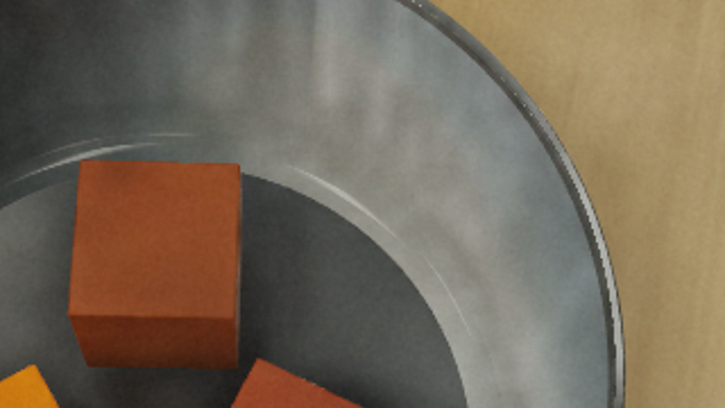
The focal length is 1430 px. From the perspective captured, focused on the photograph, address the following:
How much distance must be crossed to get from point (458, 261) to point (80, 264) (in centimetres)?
6.4

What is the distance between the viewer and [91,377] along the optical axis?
234mm

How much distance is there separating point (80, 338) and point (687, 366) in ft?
0.336

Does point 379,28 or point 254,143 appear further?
point 254,143

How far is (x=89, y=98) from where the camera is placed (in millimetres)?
241

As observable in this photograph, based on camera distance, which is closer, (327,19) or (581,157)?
(327,19)

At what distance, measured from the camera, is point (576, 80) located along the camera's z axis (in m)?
0.266

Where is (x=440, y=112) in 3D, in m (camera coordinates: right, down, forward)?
(0.012, -0.014, 0.215)

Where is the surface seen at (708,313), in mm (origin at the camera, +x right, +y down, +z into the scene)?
(60, 19, 249)

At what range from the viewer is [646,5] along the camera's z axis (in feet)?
0.900

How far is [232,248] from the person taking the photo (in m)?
0.217

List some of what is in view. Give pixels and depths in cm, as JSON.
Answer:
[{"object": "red block", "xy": [148, 225], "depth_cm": 21.8}]

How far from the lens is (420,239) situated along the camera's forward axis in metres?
0.245

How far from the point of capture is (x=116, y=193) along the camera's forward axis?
21.9cm

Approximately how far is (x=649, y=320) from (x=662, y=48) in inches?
2.16

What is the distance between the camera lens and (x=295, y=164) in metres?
0.250
